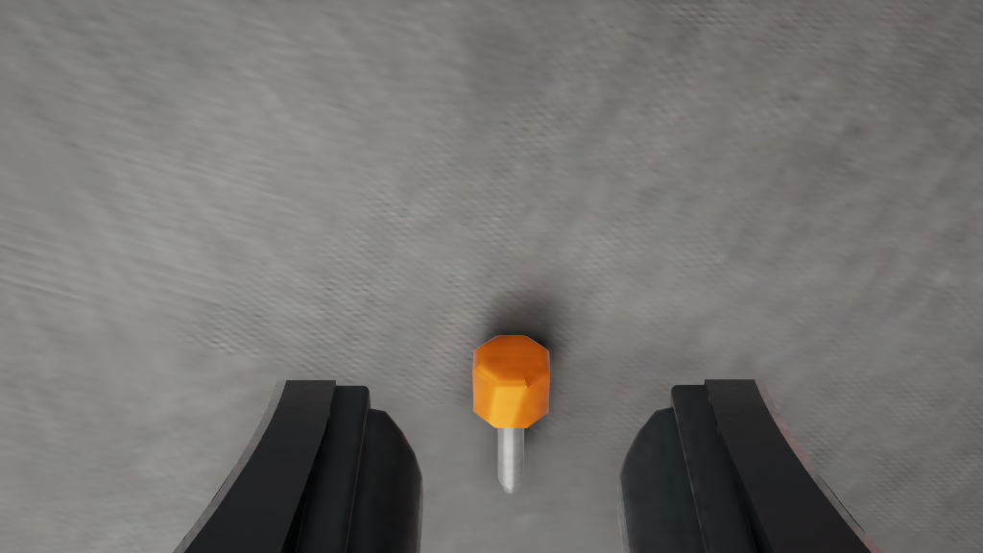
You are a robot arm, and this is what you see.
Laterally, the spot at (416, 158) lies away from the gripper tips by 1.3 centimeters left.
Laterally, the spot at (32, 530) lies away from the gripper tips by 8.3 centimeters left.
The pin near (511, 376) lies ahead of the gripper tips, along the gripper axis, by 1.9 centimeters.
The distance from the fingertips to the spot at (515, 476) is 3.6 centimeters.
Moving straight along its axis, the tool tip reaches the level of the spot at (32, 530) after 3.6 centimeters.
